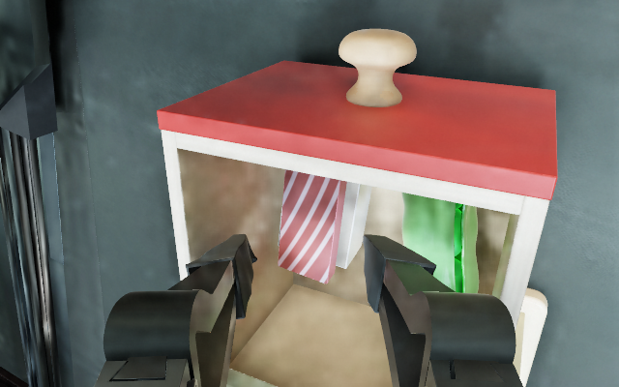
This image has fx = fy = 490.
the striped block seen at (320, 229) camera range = 0.208 metres
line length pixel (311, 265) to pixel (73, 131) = 0.199 metres
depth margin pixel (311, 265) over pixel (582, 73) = 0.032 metres
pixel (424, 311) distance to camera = 0.120 metres
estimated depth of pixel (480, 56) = 0.198 metres
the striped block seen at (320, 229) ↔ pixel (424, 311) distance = 0.092 metres
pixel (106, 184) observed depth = 0.326 metres
